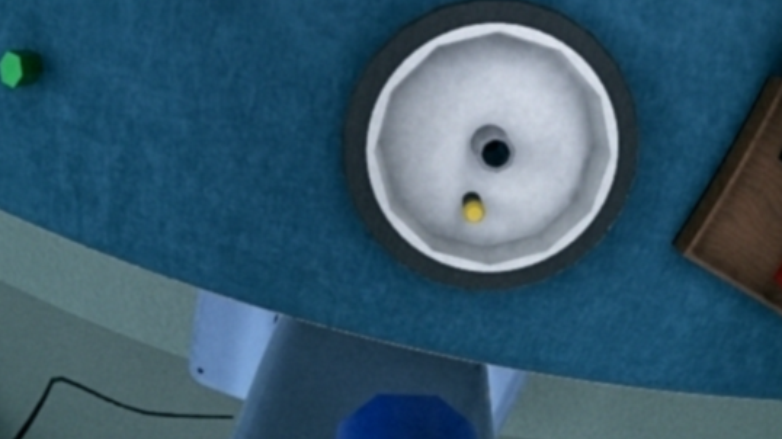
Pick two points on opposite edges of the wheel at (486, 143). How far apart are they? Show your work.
Actual span ≈ 13.8 cm
Endpoints: (341, 143), (639, 143)
Span in the image = 639 − 341 = 298 px
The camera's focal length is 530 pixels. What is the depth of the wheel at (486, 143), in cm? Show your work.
Depth = focal length × actual span / span in the image = 530 × 13.8 / 298 = 24.5 cm
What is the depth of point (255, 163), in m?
0.27
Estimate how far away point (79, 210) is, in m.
0.28
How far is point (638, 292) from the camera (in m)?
0.28
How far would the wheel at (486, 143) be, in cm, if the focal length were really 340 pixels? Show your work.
Depth = focal length × actual span / span in the image = 340 × 13.8 / 298 = 15.7 cm
